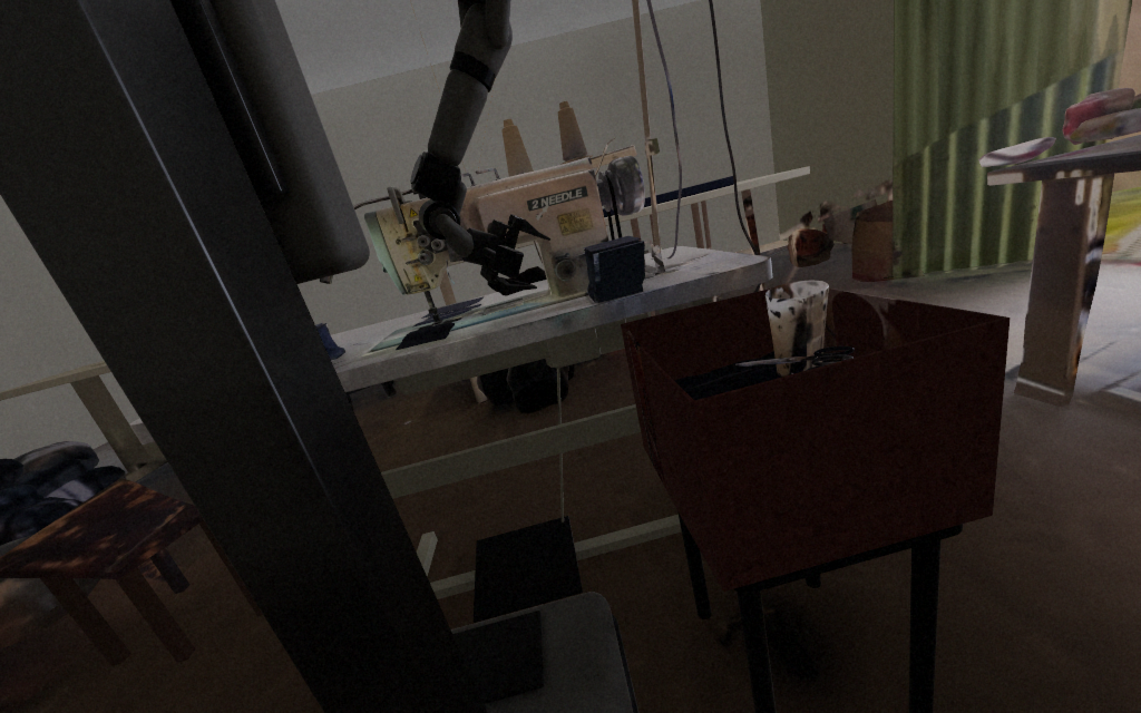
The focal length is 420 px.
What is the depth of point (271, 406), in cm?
32.3
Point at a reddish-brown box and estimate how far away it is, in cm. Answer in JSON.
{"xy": [805, 487], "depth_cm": 49.3}
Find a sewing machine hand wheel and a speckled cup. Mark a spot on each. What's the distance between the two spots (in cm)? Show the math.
Sewing machine hand wheel: at (624, 181), depth ≈ 81.8 cm
Speckled cup: at (807, 325), depth ≈ 64.4 cm
Difference across the image ≈ 39.2 cm
Depth difference = 81.8 − 64.4 = 17.4 cm
Total distance = √(difference across the image² + depth difference²) = √(39.2² + 17.4²) = 42.9 cm
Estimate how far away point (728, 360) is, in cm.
83.7
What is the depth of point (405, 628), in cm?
42.0
